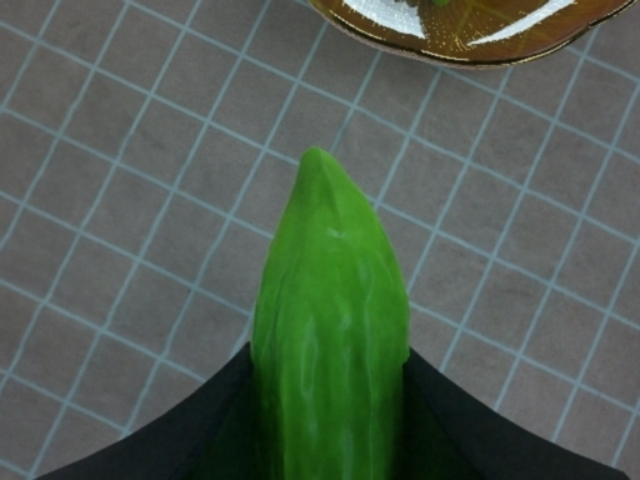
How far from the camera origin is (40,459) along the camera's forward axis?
20.3 cm

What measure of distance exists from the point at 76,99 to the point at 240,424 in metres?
0.23

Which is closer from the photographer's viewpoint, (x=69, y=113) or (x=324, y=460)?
(x=324, y=460)

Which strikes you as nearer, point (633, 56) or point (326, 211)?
point (326, 211)

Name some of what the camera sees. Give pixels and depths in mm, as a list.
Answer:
- green vegetable [334, 245]: 88 mm

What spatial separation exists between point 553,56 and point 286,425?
0.26 meters

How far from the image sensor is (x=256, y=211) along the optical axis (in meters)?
0.21

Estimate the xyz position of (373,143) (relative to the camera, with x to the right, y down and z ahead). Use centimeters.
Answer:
(3.3, -6.0, 21.2)

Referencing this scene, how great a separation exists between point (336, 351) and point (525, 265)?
17.8 centimetres

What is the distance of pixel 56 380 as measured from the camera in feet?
0.67

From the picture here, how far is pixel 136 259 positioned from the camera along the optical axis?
0.21m

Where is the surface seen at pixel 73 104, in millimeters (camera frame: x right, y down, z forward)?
(-153, -84, 212)

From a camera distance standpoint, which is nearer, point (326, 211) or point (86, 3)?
point (326, 211)

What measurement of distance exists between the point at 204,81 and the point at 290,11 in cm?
7.1

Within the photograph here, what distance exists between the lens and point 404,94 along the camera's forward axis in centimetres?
21.5

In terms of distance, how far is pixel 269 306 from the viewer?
0.09 meters

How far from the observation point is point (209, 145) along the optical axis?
21.2cm

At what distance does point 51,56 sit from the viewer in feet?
0.70
